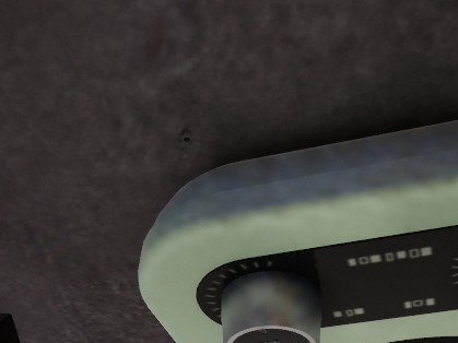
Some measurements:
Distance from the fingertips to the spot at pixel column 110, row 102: 13.6 cm.
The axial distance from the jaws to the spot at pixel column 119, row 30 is 11.5 cm.
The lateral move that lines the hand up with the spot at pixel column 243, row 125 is 1.0 cm left.
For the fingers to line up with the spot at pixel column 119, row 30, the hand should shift 4.7 cm left.
